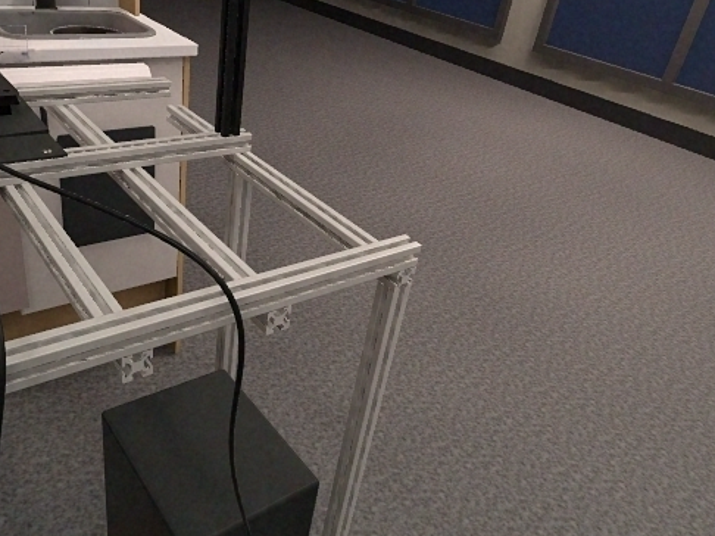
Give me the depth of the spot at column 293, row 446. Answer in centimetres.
116 centimeters

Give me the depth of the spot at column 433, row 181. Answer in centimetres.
236 centimeters

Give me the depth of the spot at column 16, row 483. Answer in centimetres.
98 centimeters

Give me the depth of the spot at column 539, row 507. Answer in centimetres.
115 centimeters

